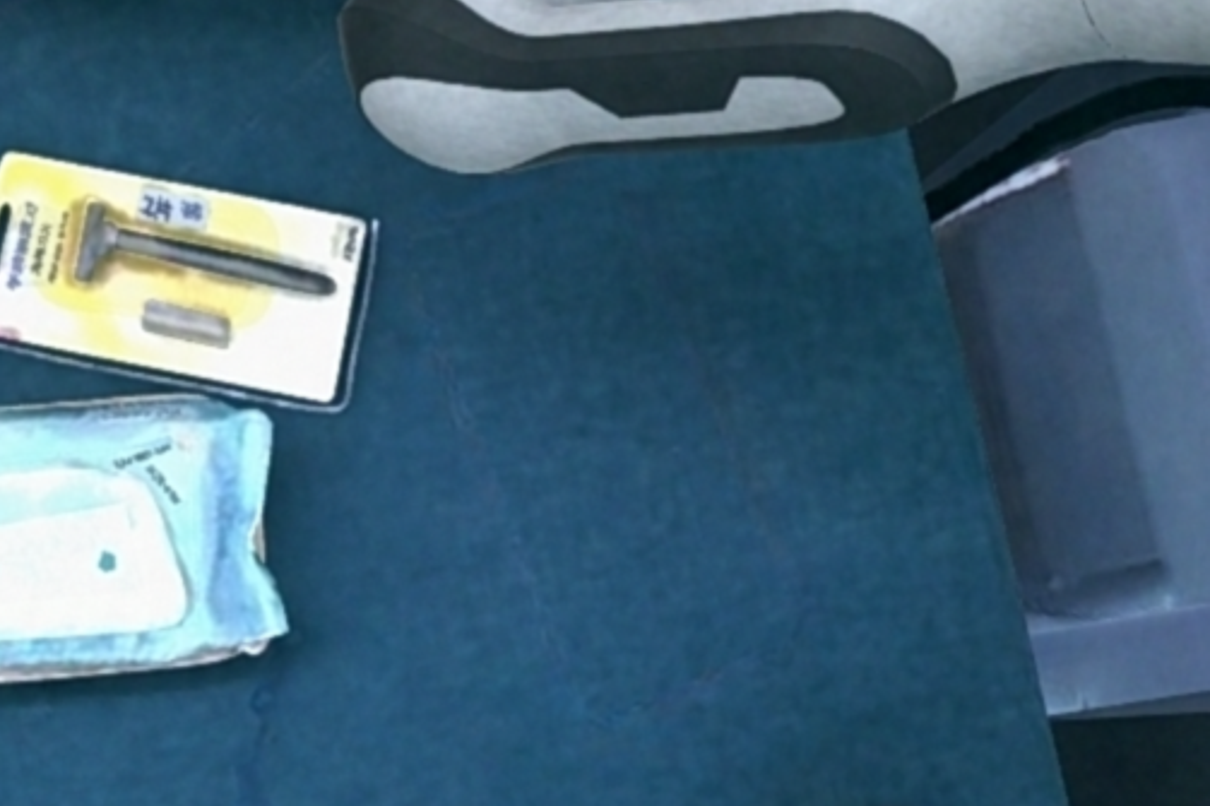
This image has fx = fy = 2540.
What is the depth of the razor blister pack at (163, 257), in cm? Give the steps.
True span ≈ 9.2 cm
Opposite edges: (143, 365), (178, 185)
Span in pixels = √((178 - 143)² + (365 - 185)²) = 183 px
Depth = focal length × true span / span in pixels = 2540 × 9.2 / 183 = 127.7 cm
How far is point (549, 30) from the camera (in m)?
0.92
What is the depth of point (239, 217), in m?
1.26
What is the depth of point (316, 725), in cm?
124.2
